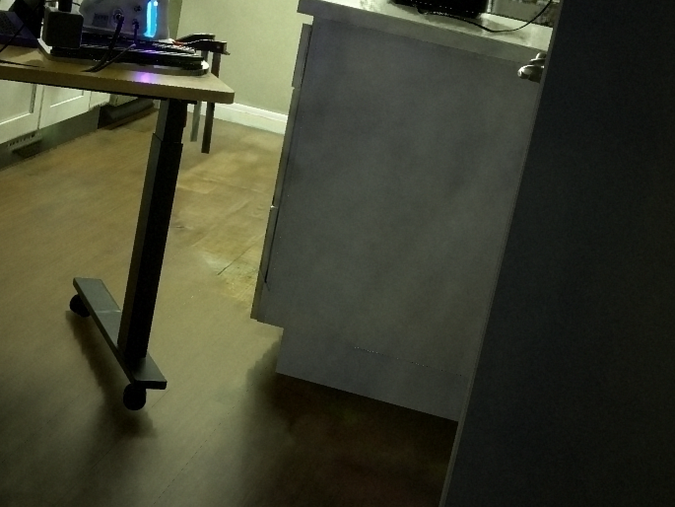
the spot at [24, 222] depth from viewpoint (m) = 4.21
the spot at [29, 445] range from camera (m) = 2.84
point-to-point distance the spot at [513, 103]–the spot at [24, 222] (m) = 1.71
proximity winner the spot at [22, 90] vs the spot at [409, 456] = spot at [409, 456]
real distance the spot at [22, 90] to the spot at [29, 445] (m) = 2.06
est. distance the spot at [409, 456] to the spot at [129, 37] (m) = 1.10
